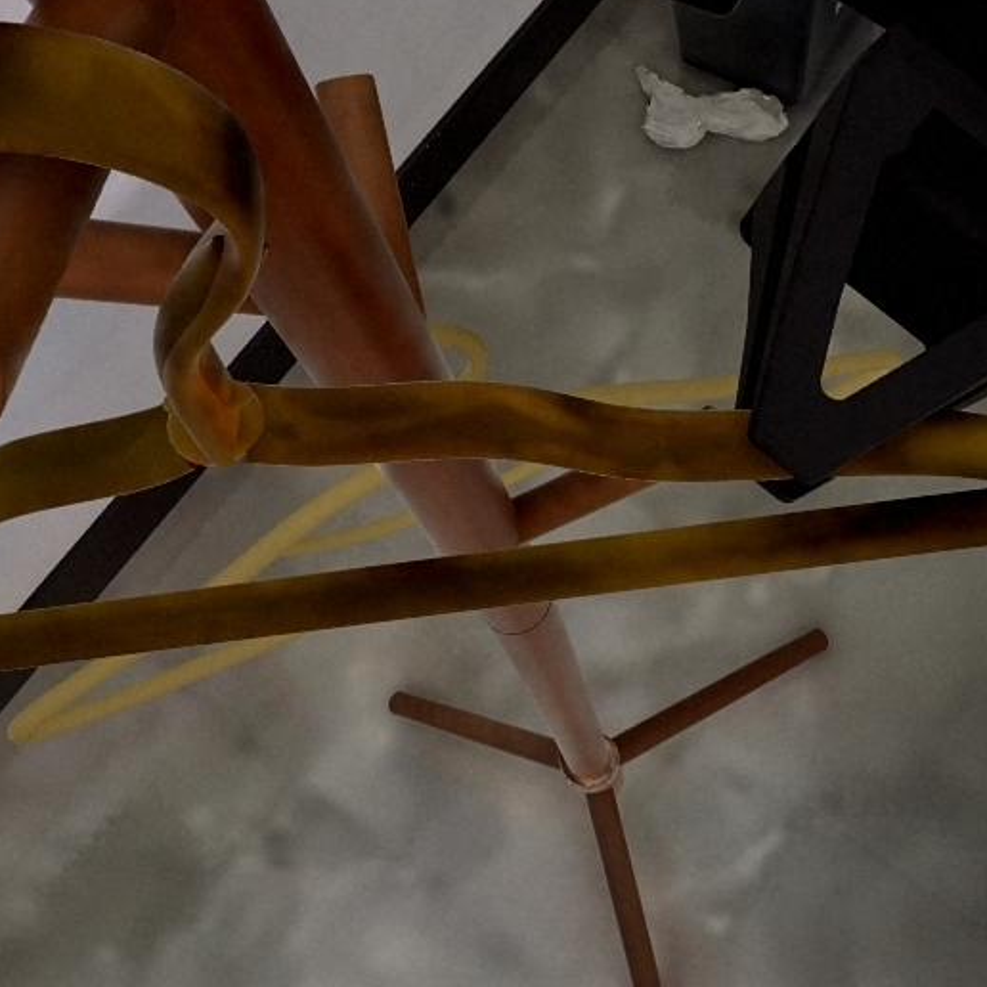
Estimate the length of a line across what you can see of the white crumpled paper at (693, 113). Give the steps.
Real size ~ 14.7 cm
Opposite edges: (646, 104), (780, 132)
Size in pixels = sqrt((780 - 646)**2 + (132 - 104)**2) = 137 px
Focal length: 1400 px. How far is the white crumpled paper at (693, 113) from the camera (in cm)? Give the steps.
Depth = focal length * real size / size in pixels = 1400 * 14.7 / 137 = 150.2 cm
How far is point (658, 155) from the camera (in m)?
1.514
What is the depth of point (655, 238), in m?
1.477
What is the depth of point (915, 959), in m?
1.206
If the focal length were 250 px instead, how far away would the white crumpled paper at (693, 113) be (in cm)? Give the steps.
Depth = focal length * real size / size in pixels = 250 * 14.7 / 137 = 26.8 cm
